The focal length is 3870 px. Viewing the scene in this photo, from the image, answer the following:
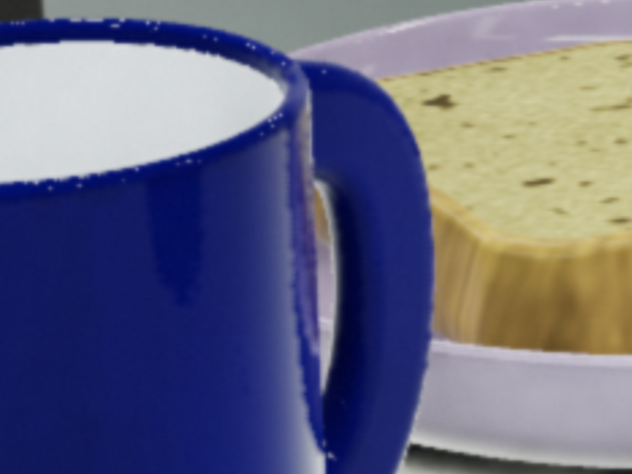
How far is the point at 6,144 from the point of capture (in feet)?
1.69

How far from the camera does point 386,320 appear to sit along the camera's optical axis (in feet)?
1.75

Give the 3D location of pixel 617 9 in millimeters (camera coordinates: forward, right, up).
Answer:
(759, 59, 45)

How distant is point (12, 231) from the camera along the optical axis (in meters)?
0.45

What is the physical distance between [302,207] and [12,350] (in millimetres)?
44

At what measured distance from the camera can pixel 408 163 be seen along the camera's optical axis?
1.742 feet

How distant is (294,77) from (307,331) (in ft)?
0.10

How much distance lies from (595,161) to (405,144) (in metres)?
0.13

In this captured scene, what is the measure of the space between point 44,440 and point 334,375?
0.08m

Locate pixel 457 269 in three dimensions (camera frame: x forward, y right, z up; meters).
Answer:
(0.634, 0.023, -0.005)

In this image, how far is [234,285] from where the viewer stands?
46.4cm

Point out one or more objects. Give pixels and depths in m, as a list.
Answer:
- blue mug (1, 253): 0.450 m

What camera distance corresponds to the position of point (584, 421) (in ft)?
1.91

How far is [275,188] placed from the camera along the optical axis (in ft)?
1.53

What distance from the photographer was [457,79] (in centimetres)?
70.4
